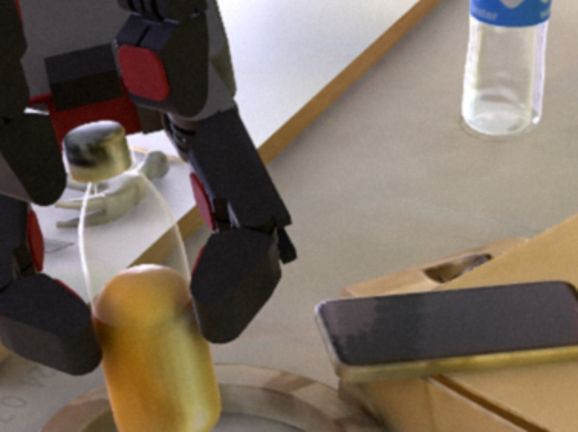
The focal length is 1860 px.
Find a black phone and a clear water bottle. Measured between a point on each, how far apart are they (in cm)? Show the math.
Black phone: at (390, 321), depth ~ 109.9 cm
Clear water bottle: at (494, 41), depth ~ 146.6 cm
Offset in the image plane ~ 22.2 cm
Depth offset = 146.6 - 109.9 = 36.7 cm
Total distance = sqrt(offset in the image plane**2 + depth offset**2) = sqrt(22.2**2 + 36.7**2) = 42.9 cm
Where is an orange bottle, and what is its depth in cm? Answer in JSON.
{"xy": [162, 391], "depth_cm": 103.1}
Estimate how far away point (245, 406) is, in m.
1.15
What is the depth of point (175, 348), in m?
1.02
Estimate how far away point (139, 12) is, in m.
1.00
